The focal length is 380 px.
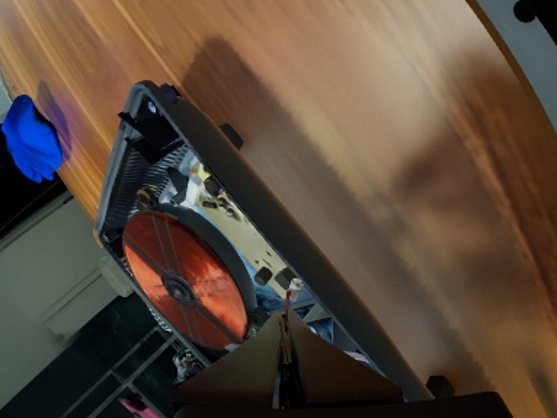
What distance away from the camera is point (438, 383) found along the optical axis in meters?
0.24

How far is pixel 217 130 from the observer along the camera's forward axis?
0.21 m

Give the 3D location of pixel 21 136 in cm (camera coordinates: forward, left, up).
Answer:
(40.0, 32.9, 9.6)

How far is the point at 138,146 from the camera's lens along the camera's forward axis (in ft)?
0.72

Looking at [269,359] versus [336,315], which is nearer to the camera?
[269,359]

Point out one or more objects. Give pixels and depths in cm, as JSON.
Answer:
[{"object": "copper induction coil", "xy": [198, 258], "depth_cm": 27.1}, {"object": "blue cloth", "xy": [32, 127], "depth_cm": 39.4}]

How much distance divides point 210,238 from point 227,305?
0.06 meters

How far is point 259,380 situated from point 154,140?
0.16 m

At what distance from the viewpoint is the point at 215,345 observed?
1.104 ft

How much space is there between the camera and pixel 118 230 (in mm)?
388

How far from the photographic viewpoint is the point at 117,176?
0.881 ft

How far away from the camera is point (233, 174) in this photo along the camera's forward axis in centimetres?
19.1

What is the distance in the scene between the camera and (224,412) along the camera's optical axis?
64 millimetres

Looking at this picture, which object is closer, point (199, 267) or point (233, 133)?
point (233, 133)

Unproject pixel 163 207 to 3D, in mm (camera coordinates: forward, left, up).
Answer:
(273, 86, 1)

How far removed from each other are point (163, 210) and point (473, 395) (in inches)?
9.57

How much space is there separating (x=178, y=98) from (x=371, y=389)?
0.569 ft

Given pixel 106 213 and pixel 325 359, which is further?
pixel 106 213
